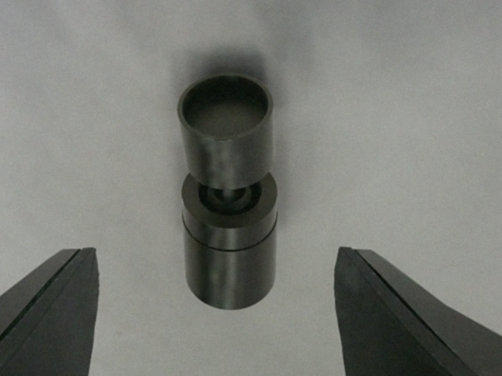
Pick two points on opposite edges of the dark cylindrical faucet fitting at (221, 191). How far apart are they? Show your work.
True size ≈ 2.6 cm
Endpoints: (181, 193), (277, 189)
Apparent size = √((277 − 181)² + (193 − 189)²) = 96 px
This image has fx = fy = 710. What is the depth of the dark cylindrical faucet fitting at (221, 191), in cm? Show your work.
Depth = focal length × true size ÷ apparent size = 710 × 2.6 ÷ 96 = 19.2 cm
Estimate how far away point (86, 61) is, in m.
0.180
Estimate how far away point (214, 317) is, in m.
0.272
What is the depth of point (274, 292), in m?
0.259
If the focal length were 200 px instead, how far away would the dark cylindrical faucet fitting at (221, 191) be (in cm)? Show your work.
Depth = focal length × true size ÷ apparent size = 200 × 2.6 ÷ 96 = 5.4 cm
